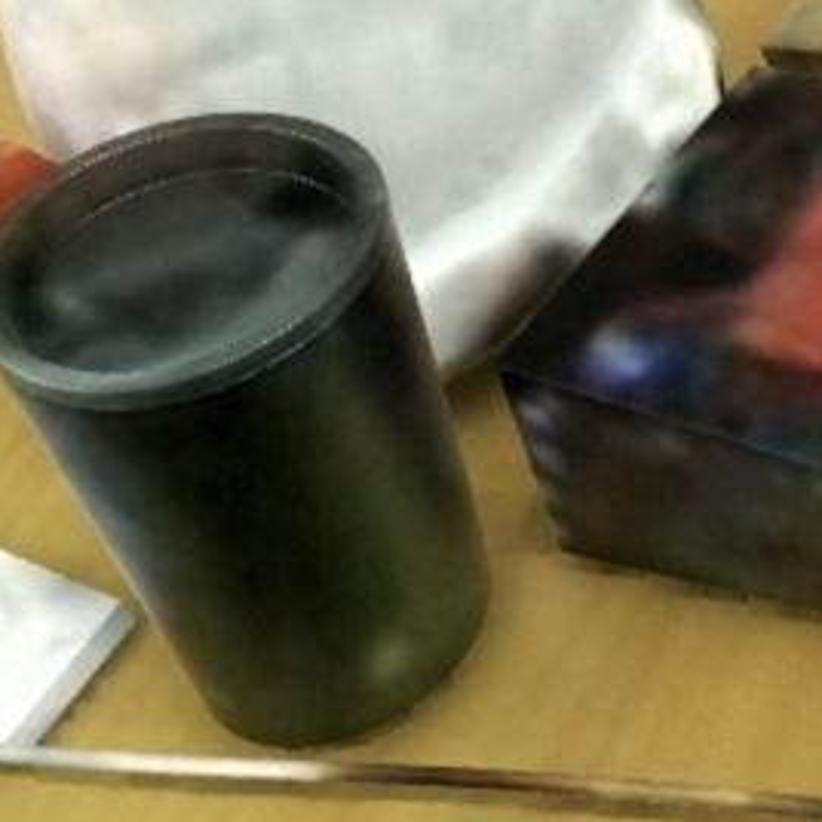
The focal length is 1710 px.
Width of the dark mug at (295, 415) please.
0.082m
Check the length of the dark mug at (295, 415).
0.136m
Report the depth value at the dark mug at (295, 415).
0.305m
What's the as-the-crow-flies distance from the dark mug at (295, 415) to the black box at (731, 403)?
0.094m
